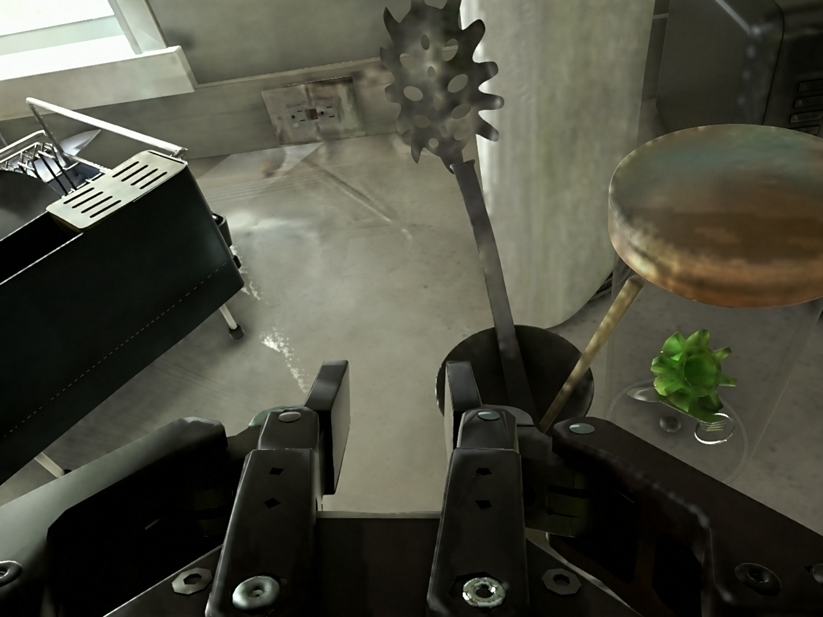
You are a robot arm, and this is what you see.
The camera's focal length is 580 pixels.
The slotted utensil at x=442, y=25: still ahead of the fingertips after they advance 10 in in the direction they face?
Nope
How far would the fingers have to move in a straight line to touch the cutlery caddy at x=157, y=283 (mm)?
Estimated at 377 mm.
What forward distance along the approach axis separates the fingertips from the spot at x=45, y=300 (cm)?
Looks like 24.6 cm.
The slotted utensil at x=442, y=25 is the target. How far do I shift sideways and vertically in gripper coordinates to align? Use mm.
You'd move 20 mm to the right and 131 mm up.
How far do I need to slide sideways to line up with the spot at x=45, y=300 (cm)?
25.8 cm to the left.
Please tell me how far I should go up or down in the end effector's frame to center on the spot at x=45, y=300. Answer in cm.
In the tool frame, the vertical correction needed to align with the spot at x=45, y=300 is 3.1 cm down.
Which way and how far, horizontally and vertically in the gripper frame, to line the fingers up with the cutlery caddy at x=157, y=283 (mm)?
In the gripper's own frame, pointing the fingers straight at the cutlery caddy at x=157, y=283 calls for a shift of 207 mm to the left and 32 mm down.
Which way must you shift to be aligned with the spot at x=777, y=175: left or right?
Right, no doubt.
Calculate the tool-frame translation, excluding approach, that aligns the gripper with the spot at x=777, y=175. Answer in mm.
In the gripper's own frame, pointing the fingers straight at the spot at x=777, y=175 calls for a shift of 182 mm to the right and 59 mm up.
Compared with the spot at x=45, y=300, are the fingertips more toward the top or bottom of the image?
The fingertips are closer to the bottom edge than the spot at x=45, y=300.
